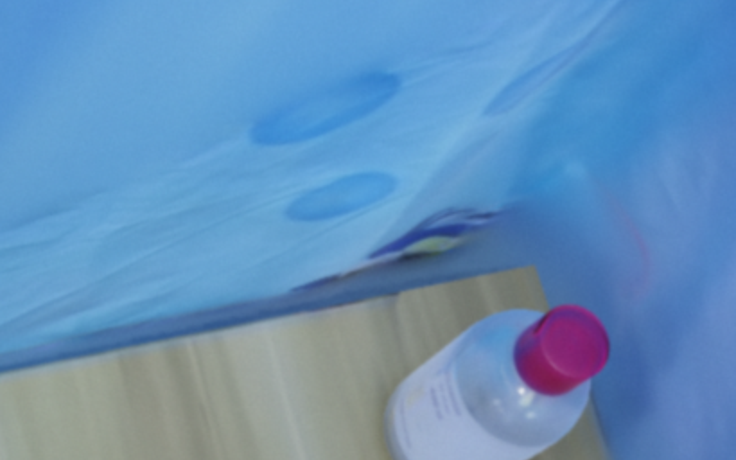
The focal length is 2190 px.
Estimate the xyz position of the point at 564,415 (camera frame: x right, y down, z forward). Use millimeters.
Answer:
(102, 96, 1135)

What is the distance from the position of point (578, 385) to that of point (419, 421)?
11.4cm

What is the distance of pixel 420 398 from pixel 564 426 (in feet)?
0.29

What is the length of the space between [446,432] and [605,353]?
4.37 inches

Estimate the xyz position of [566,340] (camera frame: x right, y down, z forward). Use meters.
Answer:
(0.100, 0.055, 1.100)

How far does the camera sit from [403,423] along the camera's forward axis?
3.976ft

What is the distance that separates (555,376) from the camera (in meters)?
1.10

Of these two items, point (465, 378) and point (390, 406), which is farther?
point (390, 406)

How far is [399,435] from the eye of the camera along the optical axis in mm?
1218

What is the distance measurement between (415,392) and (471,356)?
0.228 ft

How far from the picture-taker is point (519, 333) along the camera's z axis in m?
1.13

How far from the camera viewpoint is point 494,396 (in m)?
1.13

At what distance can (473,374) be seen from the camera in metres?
1.14

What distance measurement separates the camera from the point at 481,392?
1131 mm

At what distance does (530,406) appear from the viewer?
1125mm

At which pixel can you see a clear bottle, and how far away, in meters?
(469,394), 1.137 meters

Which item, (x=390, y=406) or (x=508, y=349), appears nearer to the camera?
(x=508, y=349)
